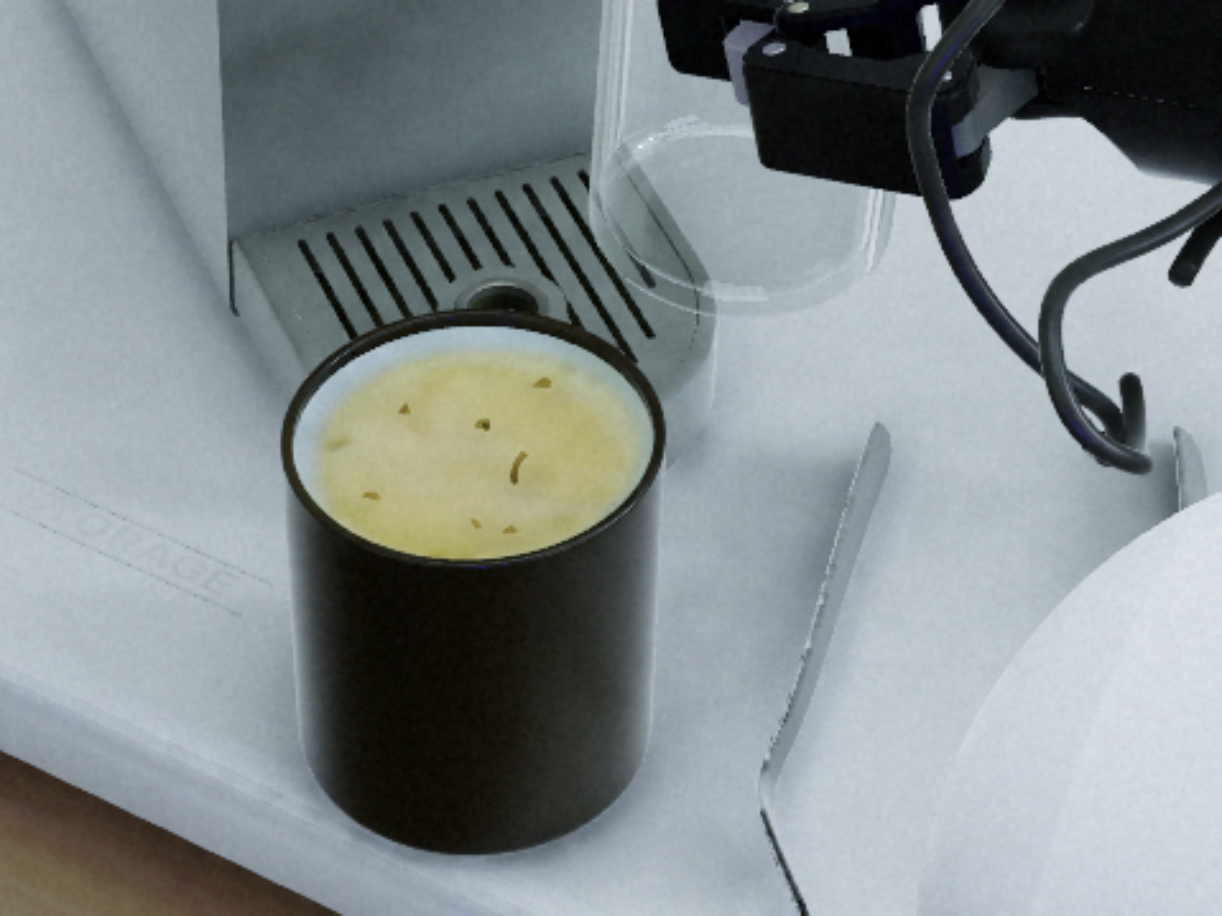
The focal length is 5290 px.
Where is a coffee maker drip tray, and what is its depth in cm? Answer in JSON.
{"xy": [294, 361], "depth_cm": 133.5}
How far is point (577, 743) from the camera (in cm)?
121.9
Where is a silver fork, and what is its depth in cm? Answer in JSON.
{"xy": [817, 641], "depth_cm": 127.3}
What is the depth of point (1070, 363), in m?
1.365
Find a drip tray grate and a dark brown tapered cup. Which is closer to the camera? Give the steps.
Drip tray grate: pixel (549, 179), depth ≈ 138.4 cm
Dark brown tapered cup: pixel (511, 473), depth ≈ 119.8 cm
Comparison: 119.8 < 138.4
Answer: dark brown tapered cup
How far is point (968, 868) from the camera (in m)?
0.589
